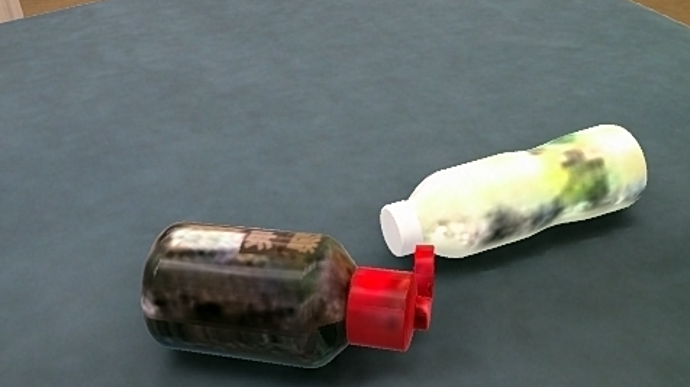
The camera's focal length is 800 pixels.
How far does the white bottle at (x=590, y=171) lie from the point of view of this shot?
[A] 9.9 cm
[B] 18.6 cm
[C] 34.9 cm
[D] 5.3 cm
C
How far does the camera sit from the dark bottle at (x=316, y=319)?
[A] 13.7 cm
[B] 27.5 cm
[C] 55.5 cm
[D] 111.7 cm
B
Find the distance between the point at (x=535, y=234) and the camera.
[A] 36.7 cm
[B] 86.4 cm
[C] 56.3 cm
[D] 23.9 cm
A
